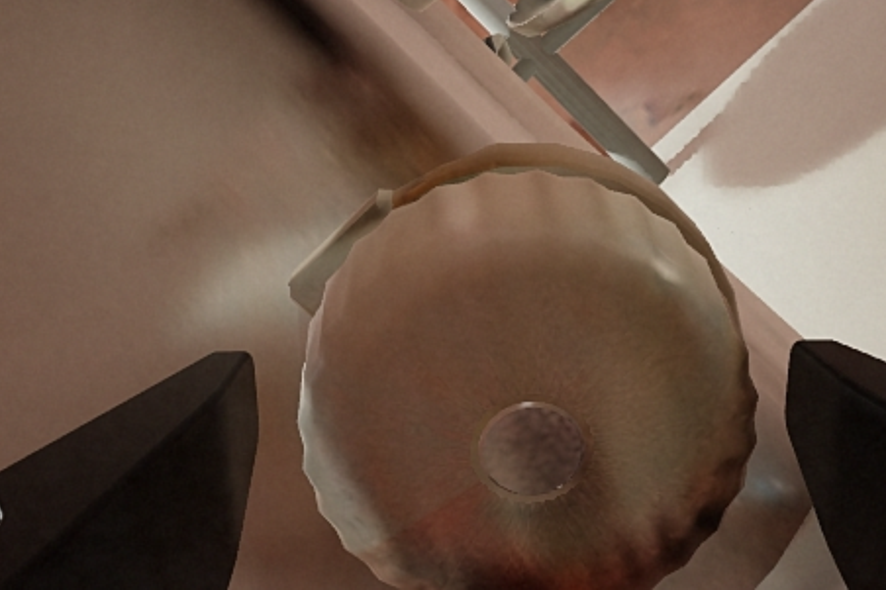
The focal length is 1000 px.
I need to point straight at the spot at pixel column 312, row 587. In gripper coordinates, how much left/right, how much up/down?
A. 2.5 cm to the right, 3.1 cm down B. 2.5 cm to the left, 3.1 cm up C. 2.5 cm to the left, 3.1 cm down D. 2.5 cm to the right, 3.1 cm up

C

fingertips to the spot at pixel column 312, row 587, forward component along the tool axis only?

0.8 cm

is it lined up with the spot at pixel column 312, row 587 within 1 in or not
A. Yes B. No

B

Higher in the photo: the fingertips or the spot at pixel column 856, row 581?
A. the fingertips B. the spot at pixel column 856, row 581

A

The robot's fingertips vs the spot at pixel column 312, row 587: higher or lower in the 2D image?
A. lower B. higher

B

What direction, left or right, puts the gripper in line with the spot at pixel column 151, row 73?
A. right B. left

B

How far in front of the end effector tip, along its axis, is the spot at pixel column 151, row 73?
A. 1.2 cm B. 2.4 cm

A

